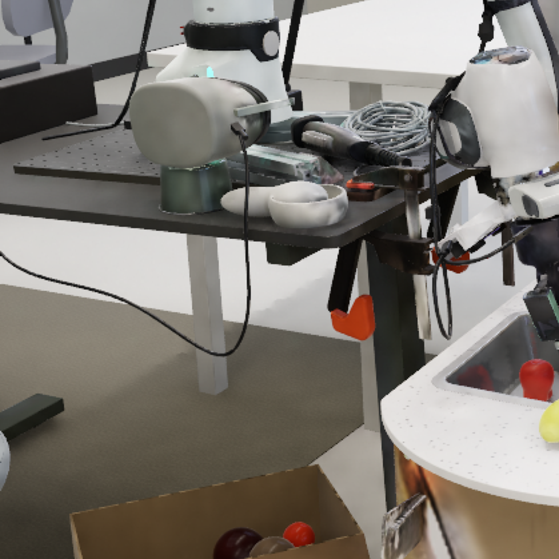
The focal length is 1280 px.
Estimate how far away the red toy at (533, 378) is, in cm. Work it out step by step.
Physical size ≈ 3.9 cm
Edges: (519, 377), (553, 381)
Apparent size = √((553 − 519)² + (381 − 377)²) = 34 px
Distance = focal length × physical size ÷ apparent size = 1280 × 3.9 ÷ 34 = 146.8 cm
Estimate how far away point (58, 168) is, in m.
1.79
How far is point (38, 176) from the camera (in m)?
1.81
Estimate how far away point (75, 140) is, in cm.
203.5
